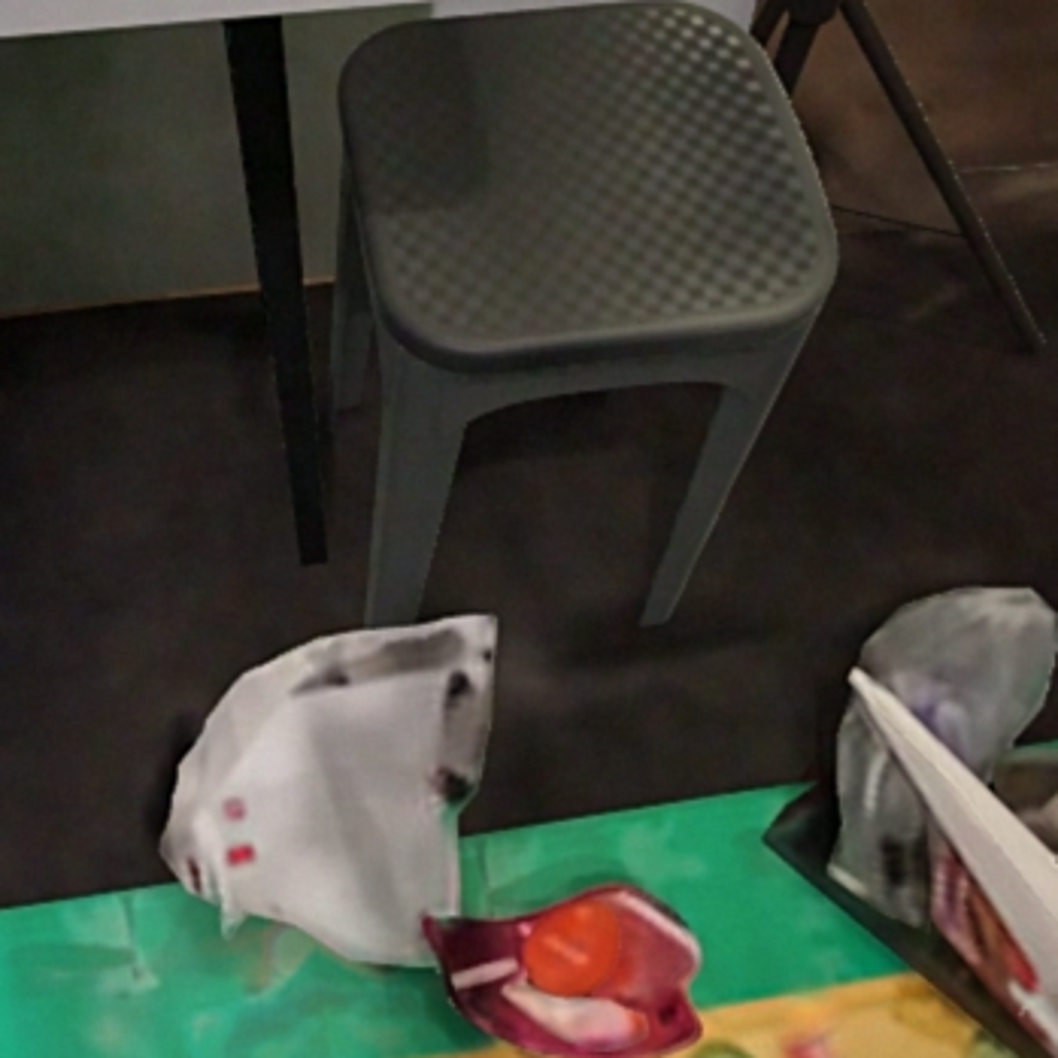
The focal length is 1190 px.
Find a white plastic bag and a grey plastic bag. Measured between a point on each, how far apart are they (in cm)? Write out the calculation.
White plastic bag: pixel (310, 741), depth ≈ 86.0 cm
Grey plastic bag: pixel (998, 650), depth ≈ 88.0 cm
Offset across the image ≈ 51.1 cm
Depth offset = 88.0 - 86.0 = 2.0 cm
Total distance = √(offset across the image² + depth offset²) = √(51.1² + 2.0²) = 51.1 cm
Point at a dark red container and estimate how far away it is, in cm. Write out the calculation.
Location: (622, 1001)
Edge pixels: (451, 1003), (700, 958)
Size in pixels = √((700 - 451)² + (1003 - 958)²) = 253 px
True size ≈ 18.7 cm
Distance = focal length · true size / size in pixels = 1190 · 18.7 / 253 = 88.0 cm
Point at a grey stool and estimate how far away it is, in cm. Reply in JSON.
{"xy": [459, 156], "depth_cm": 69.2}
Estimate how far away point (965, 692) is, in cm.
88.3
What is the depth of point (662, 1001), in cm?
89.1
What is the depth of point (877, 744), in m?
0.904
